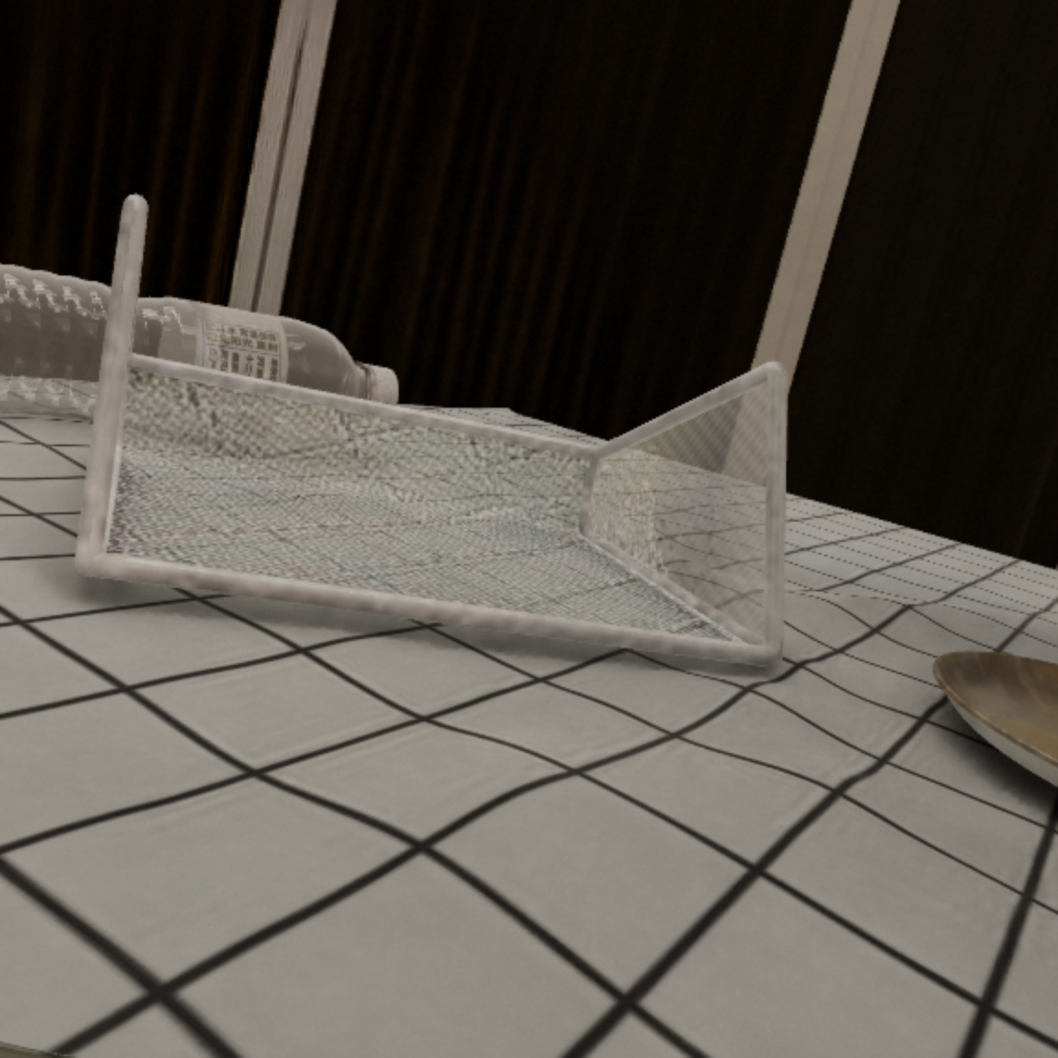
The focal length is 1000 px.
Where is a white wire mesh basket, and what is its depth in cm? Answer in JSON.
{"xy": [465, 520], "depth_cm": 38.9}
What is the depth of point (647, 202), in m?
0.948
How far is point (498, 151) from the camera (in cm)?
90.1
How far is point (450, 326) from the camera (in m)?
0.938
